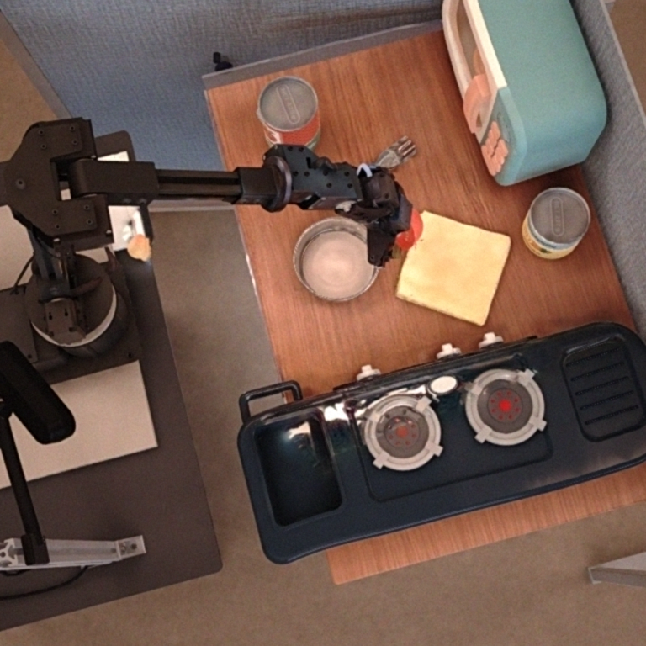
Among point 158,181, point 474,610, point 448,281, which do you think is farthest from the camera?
point 474,610

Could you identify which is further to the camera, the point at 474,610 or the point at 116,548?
the point at 474,610

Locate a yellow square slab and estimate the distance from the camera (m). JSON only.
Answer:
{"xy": [436, 268], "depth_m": 1.144}

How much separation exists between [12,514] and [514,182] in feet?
2.194

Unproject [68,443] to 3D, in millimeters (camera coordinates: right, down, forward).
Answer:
(-282, 134, 1120)

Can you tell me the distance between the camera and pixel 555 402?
1.068 metres

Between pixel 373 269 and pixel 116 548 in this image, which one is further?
pixel 373 269

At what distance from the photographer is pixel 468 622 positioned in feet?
5.752

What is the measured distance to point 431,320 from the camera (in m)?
1.139

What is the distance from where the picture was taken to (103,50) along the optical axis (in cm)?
135.6

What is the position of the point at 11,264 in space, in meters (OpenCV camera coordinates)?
(-0.360, -0.068, 1.168)

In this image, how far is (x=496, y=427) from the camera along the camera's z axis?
1064mm

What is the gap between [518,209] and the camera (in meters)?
1.163

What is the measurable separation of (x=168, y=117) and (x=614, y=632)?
1.143 metres

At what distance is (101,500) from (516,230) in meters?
0.558

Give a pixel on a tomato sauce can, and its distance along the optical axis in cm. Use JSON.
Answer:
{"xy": [290, 121], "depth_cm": 111.8}

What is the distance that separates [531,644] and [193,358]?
785mm

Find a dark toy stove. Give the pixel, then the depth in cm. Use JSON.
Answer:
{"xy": [315, 445], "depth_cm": 109.9}

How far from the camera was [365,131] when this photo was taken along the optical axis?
3.908ft

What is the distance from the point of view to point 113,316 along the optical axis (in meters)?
1.057
